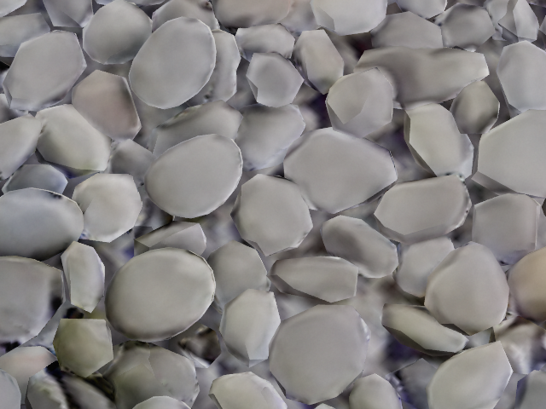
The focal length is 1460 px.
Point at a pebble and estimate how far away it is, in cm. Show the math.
Pixel: (157, 62)
Endpoints: (145, 40), (203, 86)
Apparent span = √((203 - 145)² + (86 - 40)²) = 74 px
Actual span ≈ 2.7 cm
Distance = focal length · actual span / apparent span = 1460 · 2.7 / 74 = 53.3 cm
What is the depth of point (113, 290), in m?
0.481
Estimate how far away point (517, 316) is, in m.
0.510
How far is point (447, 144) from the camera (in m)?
0.542
